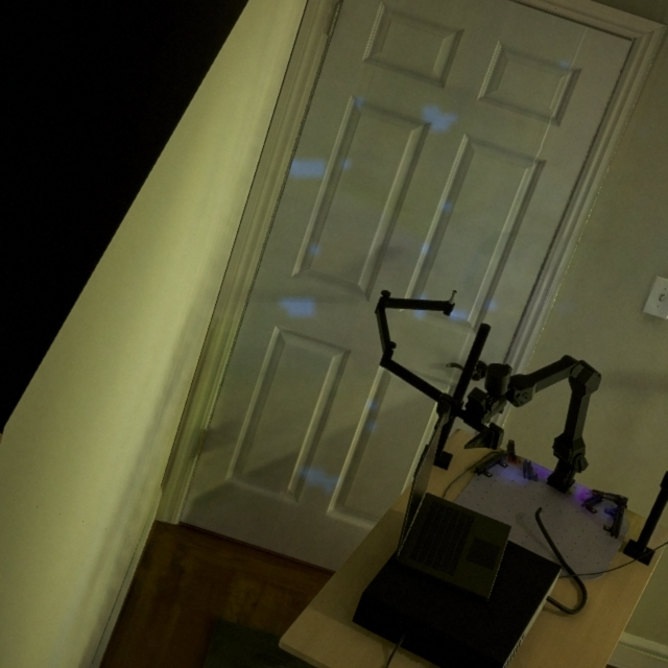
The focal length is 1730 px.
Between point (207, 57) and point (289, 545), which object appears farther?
point (289, 545)

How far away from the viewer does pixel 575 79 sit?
4885 mm

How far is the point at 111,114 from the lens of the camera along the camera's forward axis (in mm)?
5380

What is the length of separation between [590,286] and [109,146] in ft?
5.109

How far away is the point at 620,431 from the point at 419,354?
0.672m

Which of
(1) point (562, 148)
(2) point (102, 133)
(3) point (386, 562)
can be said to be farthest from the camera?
(2) point (102, 133)

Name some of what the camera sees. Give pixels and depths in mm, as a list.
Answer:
- laptop (449,533): 4187 mm

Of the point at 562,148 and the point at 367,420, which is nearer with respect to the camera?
the point at 562,148

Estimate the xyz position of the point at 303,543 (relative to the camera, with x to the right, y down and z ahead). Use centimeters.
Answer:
(-10.1, 68.8, 569.7)

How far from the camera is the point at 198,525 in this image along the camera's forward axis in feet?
18.749

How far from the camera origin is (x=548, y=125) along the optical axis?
4.952 meters

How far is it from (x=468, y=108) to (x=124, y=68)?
1.096 m

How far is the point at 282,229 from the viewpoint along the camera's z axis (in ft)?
17.041

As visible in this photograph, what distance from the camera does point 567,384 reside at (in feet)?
17.454

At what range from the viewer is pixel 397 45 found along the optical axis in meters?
4.898

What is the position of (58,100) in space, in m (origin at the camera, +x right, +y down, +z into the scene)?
(-0.854, -0.724, 5.380)

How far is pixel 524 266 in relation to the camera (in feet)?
16.932

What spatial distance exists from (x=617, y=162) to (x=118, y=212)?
5.256 ft
